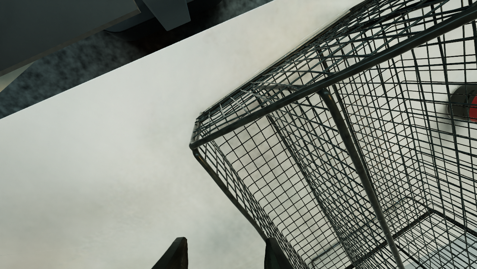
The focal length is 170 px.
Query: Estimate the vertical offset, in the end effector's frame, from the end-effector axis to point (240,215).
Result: down 89 mm
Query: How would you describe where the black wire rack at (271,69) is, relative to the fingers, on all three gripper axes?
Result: right 39 mm, up 118 mm and forward 93 mm
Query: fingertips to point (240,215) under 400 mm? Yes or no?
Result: yes
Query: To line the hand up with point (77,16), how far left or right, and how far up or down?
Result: left 131 mm and up 159 mm
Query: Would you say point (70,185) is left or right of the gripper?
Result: left
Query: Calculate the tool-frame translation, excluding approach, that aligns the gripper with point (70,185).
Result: left 198 mm and down 14 mm
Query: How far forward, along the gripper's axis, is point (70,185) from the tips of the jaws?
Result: 109 mm
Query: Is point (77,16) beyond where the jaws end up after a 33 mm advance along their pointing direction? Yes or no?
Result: yes
